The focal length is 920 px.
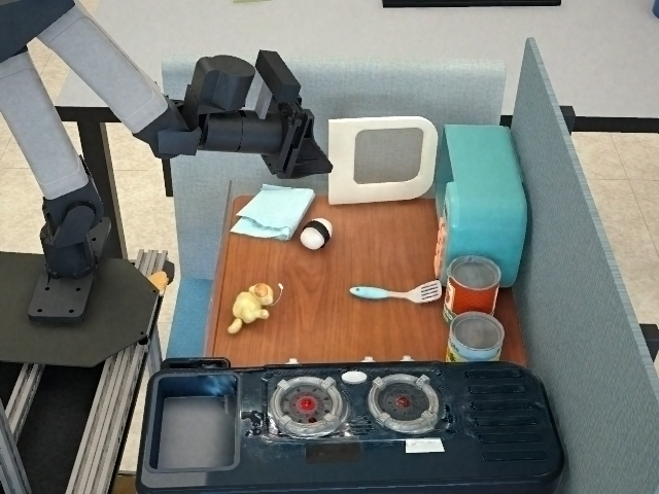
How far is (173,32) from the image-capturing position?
1737 millimetres

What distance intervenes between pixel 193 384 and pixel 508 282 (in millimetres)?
443

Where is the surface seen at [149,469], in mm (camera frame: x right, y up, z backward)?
(-191, -237, -977)

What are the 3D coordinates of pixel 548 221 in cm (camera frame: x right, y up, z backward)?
(26.4, 3.0, -110.6)

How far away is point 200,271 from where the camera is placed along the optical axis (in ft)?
5.092

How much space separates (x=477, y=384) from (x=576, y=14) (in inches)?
40.19

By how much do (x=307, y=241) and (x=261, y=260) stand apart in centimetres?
7.1

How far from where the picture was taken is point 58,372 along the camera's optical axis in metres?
1.182

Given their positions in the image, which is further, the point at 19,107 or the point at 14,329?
the point at 14,329

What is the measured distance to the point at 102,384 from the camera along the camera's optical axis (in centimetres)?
111.6

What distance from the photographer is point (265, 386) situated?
3.513 feet

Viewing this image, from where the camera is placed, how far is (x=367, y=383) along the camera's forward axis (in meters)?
1.078

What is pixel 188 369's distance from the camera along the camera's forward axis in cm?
108.5

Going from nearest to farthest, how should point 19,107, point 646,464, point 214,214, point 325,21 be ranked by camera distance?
point 646,464 < point 19,107 < point 214,214 < point 325,21

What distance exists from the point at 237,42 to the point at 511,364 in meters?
0.894

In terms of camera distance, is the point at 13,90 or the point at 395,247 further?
the point at 395,247

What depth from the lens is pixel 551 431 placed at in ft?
3.366
